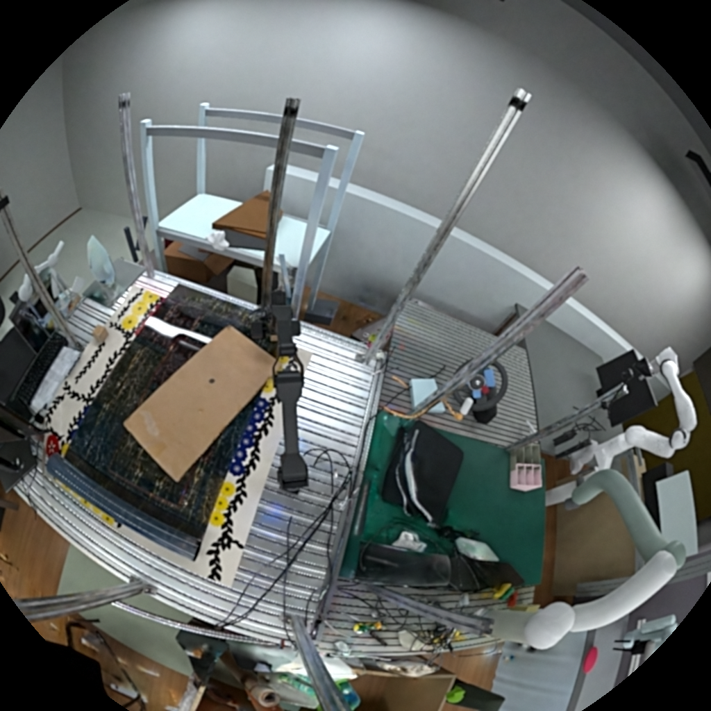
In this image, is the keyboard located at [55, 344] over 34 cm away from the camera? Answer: yep
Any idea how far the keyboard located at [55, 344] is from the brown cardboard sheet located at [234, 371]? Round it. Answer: Looks like 87 cm.
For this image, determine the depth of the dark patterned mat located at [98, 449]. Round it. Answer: About 68 cm.
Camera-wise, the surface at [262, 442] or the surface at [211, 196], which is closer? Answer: The surface at [262, 442] is in front.
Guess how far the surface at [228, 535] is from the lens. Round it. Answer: About 70 cm.
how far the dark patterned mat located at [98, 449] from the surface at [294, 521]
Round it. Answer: It comes to 72 cm.
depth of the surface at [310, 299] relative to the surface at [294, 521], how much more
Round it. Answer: About 127 cm.
